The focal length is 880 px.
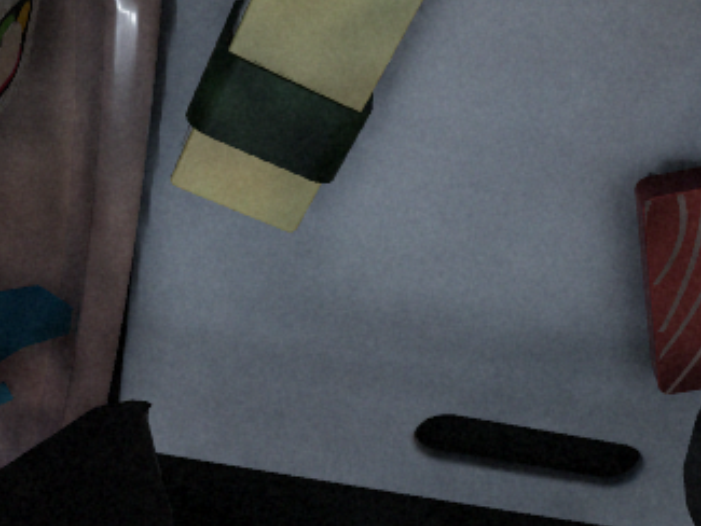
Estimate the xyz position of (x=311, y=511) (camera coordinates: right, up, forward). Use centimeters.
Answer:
(-1.3, -9.3, 33.8)

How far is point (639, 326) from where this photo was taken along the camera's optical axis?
0.874ft

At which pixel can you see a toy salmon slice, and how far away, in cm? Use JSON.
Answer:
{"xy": [689, 270], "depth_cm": 23.7}

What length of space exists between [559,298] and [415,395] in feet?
0.20

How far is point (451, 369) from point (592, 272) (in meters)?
0.06

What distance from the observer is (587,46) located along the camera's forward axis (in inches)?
8.33

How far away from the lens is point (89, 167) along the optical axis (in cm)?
24.2

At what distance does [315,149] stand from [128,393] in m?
0.14

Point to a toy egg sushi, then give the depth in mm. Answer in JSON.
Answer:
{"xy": [275, 128], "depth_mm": 190}

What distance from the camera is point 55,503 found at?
0.253 ft

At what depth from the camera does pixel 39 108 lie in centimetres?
23.5

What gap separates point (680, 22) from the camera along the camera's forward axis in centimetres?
20.6

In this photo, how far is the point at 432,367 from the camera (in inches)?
11.04

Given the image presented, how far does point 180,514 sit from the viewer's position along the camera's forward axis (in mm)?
328

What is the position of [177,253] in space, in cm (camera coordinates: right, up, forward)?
(-4.9, 0.3, 25.7)
